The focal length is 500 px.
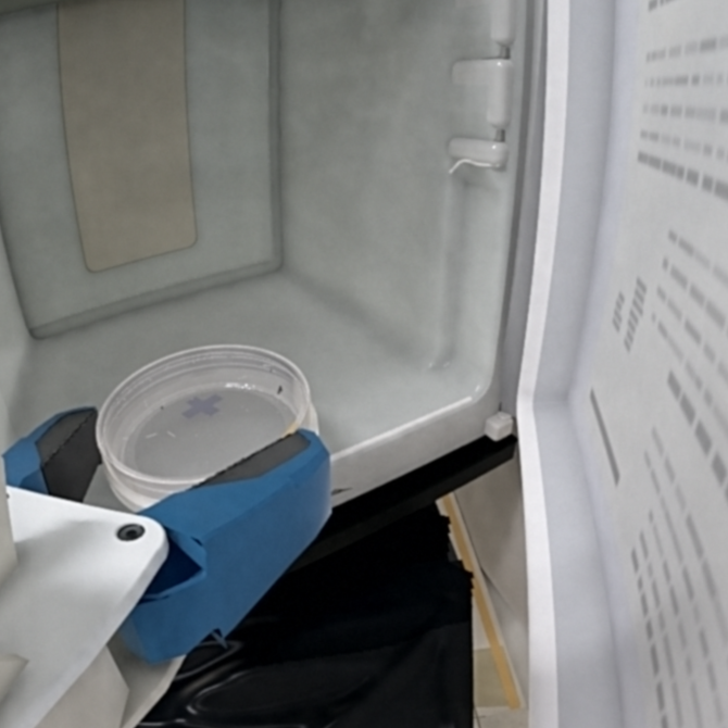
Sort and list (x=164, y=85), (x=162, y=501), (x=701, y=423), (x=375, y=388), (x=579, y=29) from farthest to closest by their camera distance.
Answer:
(x=164, y=85), (x=375, y=388), (x=579, y=29), (x=162, y=501), (x=701, y=423)

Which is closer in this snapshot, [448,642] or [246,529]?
[246,529]

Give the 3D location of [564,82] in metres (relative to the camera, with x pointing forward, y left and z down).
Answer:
(0.154, -0.073, -0.104)

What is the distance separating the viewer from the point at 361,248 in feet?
1.08

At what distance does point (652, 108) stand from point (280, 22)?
0.33 metres

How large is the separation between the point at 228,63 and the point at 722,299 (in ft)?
1.20

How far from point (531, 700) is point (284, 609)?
0.15 meters

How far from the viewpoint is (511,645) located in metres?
0.34

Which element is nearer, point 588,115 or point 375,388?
point 588,115

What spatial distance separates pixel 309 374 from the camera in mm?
290

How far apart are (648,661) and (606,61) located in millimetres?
187

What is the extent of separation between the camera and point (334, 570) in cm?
25.1

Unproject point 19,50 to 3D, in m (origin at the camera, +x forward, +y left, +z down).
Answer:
(0.238, 0.236, -0.213)

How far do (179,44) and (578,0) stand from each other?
283 mm

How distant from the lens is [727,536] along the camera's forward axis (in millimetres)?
70

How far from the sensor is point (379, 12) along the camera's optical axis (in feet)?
0.81

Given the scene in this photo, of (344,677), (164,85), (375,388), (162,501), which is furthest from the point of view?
(164,85)

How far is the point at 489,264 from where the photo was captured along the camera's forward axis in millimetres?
244

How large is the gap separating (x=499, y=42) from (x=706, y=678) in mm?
237

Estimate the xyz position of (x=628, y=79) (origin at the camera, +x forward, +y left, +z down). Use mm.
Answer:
(128, -84, -92)

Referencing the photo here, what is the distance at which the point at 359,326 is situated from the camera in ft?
1.11

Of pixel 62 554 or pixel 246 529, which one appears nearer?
pixel 62 554

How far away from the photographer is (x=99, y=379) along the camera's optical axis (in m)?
0.29
